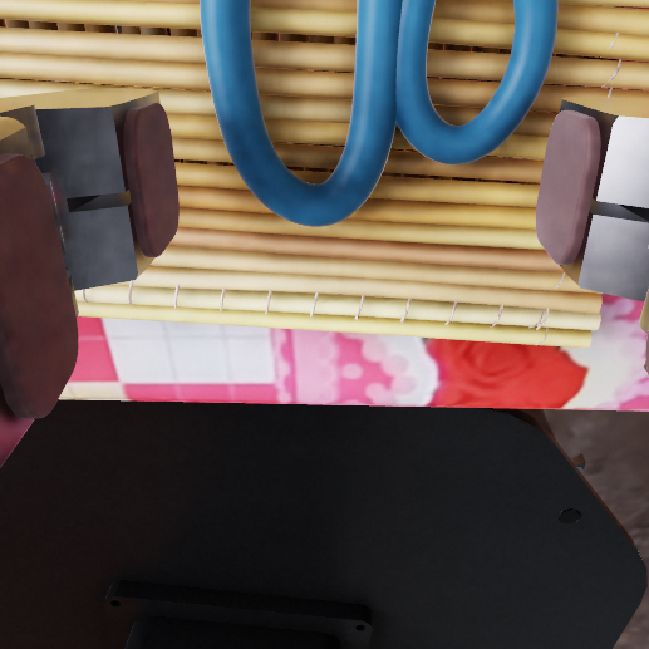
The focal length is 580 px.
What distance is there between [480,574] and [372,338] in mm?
225

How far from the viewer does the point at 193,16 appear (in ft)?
0.508

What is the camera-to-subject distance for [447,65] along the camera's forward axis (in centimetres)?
15.7

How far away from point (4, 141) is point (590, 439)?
65.2 cm

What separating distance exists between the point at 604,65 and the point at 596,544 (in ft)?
0.944

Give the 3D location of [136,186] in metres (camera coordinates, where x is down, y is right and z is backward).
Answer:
(-0.027, -0.036, -0.115)

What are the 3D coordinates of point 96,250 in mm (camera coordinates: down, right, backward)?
(-14, -44, -115)

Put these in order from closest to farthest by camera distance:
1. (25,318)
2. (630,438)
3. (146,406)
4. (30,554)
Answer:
1. (25,318)
2. (146,406)
3. (30,554)
4. (630,438)

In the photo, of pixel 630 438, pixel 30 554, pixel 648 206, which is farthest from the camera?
pixel 630 438

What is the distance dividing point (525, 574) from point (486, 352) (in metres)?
0.215

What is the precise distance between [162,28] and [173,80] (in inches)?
0.63

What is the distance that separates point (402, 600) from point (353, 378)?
0.740 feet

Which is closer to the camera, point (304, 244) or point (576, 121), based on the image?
point (576, 121)

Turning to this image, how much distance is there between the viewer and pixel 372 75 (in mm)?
148

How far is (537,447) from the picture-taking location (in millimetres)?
307

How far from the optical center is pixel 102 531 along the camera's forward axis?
0.359 meters

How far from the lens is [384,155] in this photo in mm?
159

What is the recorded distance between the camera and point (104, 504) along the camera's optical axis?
1.137ft

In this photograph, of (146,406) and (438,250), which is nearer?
(438,250)

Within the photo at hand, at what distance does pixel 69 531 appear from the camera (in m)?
0.360

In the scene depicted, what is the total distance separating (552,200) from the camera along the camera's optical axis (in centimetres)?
13.0

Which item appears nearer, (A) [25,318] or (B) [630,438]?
(A) [25,318]

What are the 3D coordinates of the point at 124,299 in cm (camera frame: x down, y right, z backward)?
(-0.8, -6.7, -19.8)
